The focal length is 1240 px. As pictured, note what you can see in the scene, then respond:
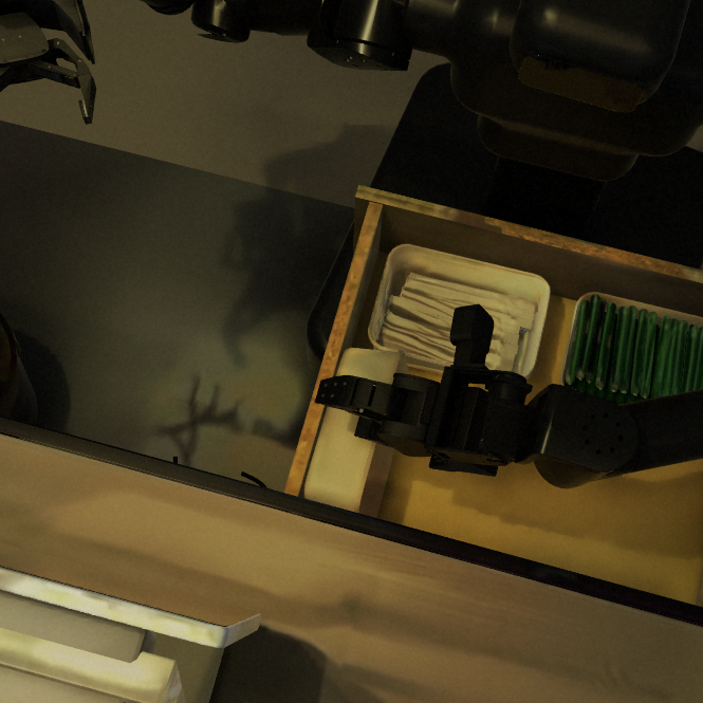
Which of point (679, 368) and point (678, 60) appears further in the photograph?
point (679, 368)

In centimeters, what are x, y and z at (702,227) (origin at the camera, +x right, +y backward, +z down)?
(59.7, -212.4, -21.0)

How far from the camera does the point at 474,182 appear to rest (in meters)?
2.147

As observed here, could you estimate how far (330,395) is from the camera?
1.381m

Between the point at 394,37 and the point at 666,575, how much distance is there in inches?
30.06

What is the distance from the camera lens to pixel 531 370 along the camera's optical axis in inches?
63.09

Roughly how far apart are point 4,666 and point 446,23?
0.767 m

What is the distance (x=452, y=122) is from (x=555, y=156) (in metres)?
0.740

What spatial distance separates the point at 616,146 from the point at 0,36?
67.1cm

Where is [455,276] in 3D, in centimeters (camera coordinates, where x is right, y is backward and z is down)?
(14.1, -170.2, -10.2)

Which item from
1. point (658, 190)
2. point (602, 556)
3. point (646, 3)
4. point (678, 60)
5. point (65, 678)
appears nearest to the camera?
point (65, 678)

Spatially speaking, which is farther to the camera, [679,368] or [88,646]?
[679,368]

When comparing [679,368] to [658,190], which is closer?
[679,368]

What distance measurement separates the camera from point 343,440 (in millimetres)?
1495

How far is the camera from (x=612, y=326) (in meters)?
1.623

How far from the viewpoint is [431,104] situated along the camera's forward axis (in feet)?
7.205

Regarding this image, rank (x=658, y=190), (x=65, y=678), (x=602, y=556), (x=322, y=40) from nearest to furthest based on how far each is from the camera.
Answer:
(x=65, y=678) < (x=322, y=40) < (x=602, y=556) < (x=658, y=190)

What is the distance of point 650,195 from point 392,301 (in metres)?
0.677

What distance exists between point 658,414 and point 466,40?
44.2 centimetres

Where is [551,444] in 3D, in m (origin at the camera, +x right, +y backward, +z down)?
(0.202, -1.255, 0.094)

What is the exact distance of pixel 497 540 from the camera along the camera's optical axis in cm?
160.1

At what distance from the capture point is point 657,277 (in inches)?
62.51

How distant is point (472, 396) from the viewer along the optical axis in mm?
1384
